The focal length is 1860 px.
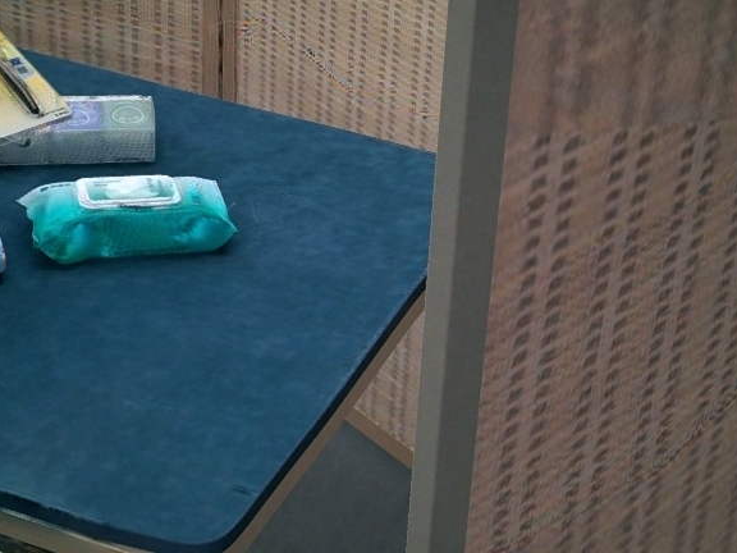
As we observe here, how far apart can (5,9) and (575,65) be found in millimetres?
2144

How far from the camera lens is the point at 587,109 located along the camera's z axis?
0.86 meters

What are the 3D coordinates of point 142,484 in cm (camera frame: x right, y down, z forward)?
(-19.0, 17.5, 156.9)

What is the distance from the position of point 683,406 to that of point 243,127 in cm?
108.9

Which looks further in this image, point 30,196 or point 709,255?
point 30,196

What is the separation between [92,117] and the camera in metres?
2.00

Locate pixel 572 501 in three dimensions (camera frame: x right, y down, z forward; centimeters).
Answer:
(11.2, 12.3, 101.9)

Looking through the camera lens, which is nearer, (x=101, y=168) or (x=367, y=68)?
(x=101, y=168)

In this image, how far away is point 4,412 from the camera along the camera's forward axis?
164.1 cm

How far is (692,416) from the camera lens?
3.591 feet

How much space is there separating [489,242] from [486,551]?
0.681ft

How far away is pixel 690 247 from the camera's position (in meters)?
1.00

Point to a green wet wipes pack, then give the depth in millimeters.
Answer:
[94, 215], 1828 millimeters

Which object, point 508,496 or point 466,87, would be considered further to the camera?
point 508,496

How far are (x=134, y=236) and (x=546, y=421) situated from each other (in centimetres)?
95.0

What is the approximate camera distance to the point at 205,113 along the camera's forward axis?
2.11 m

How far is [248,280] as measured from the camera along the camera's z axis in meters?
1.83

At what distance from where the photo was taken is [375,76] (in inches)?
96.92
